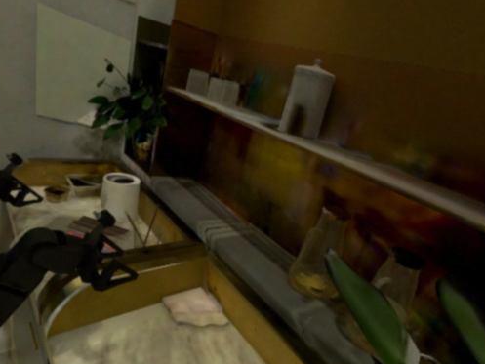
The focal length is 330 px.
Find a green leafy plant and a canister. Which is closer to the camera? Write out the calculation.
Green leafy plant: at (141, 131), depth ≈ 142.9 cm
Canister: at (310, 93), depth ≈ 81.9 cm
Comparison: 81.9 < 142.9
Closer: canister
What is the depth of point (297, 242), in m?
1.009
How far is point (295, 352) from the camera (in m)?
0.728
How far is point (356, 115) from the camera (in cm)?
83.6
